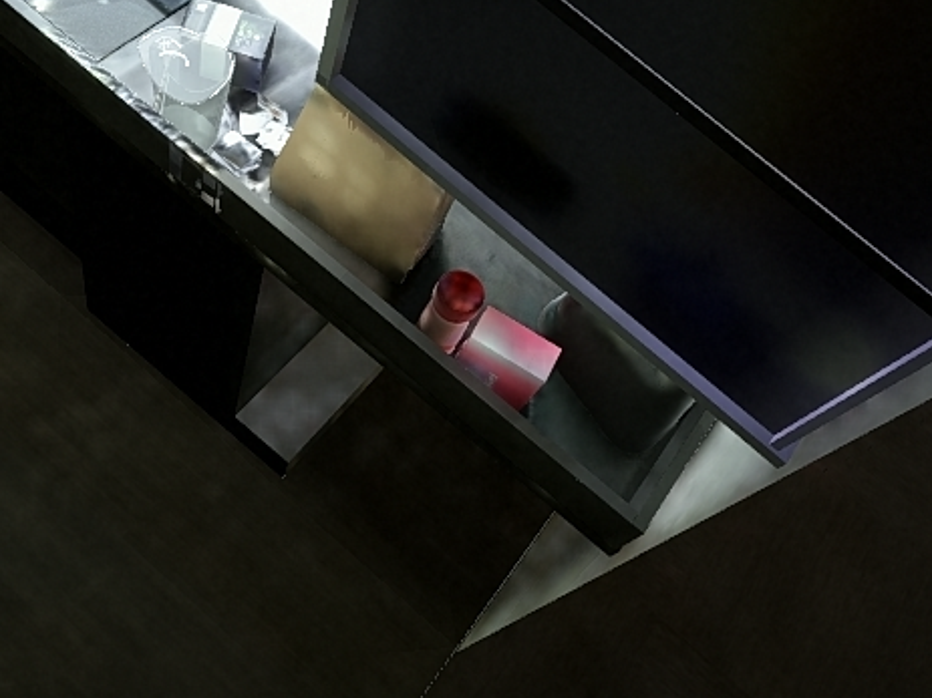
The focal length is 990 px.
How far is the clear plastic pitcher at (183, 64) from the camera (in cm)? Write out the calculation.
Real size ≈ 12.1 cm
Endpoints: (152, 80), (225, 43)
Size in pixels = sqrt((225 - 152)^2 + (80 - 43)^2) = 82 px
Distance = focal length * real size / size in pixels = 990 * 12.1 / 82 = 146.1 cm
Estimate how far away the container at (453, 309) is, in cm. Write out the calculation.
Real size ≈ 5.9 cm
Endpoints: (433, 296), (468, 319)
Size in pixels = sqrt((468 - 433)^2 + (319 - 296)^2) = 42 px
Distance = focal length * real size / size in pixels = 990 * 5.9 / 42 = 139.1 cm
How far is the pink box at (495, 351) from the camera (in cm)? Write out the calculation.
Real size ≈ 12.0 cm
Endpoints: (469, 334), (543, 382)
Size in pixels = sqrt((543 - 469)^2 + (382 - 334)^2) = 88 px
Distance = focal length * real size / size in pixels = 990 * 12.0 / 88 = 135.0 cm
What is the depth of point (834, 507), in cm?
258.2
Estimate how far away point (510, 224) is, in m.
1.08
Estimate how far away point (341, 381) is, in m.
2.22
